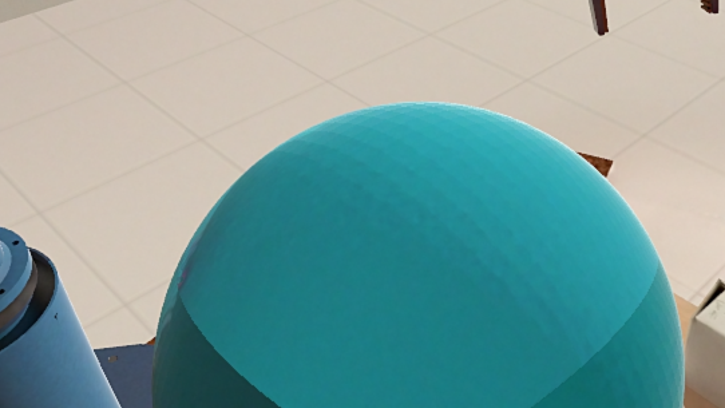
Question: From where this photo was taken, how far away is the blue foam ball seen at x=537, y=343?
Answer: 9.2 cm.

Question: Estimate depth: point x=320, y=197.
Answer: 10.3 cm.

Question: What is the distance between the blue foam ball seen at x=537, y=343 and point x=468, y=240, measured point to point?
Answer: 1.5 cm.

